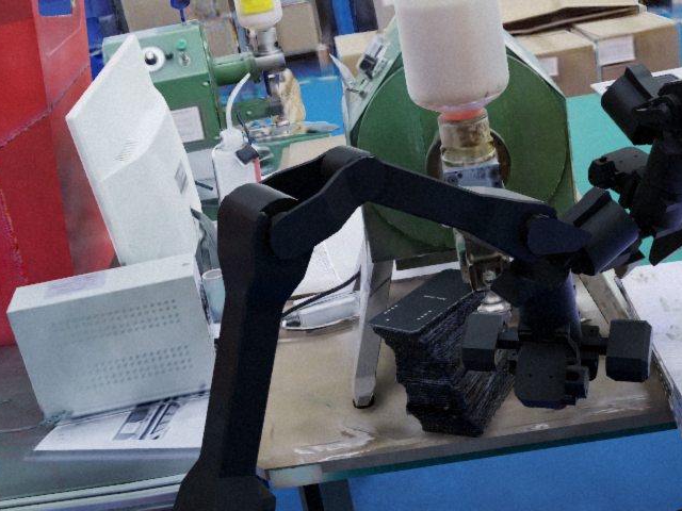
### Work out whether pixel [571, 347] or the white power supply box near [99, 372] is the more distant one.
The white power supply box near [99, 372]

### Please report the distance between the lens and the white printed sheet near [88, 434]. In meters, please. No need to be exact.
1.3 m

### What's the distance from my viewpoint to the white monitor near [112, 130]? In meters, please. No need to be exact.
1.4 m

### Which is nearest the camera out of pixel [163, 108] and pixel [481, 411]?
Pixel [481, 411]

